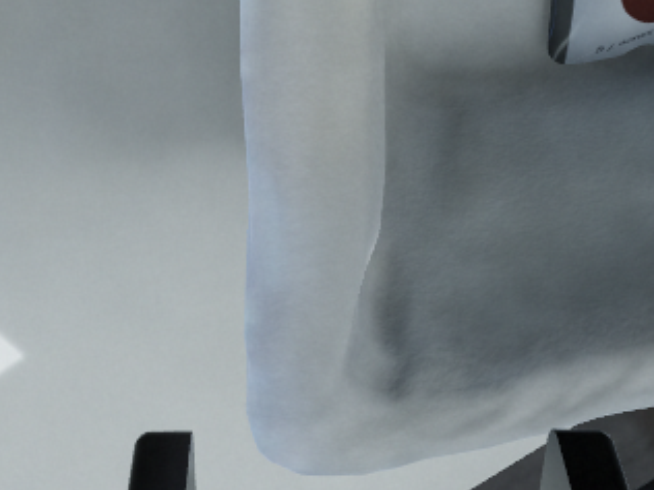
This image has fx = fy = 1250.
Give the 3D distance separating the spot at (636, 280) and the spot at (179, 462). About 136 millimeters.
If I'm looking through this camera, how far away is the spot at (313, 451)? The spot at (313, 451) sits about 225 millimeters away.
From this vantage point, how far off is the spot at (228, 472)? About 350 millimeters.
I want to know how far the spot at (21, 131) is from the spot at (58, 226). Best guess: 27 millimeters.
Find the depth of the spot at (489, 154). 267 millimeters, roughly.
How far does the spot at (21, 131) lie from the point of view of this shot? The depth is 275 millimeters.
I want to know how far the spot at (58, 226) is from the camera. The camera is 292 millimeters from the spot at (58, 226).
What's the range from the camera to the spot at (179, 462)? It's about 133 millimeters away.
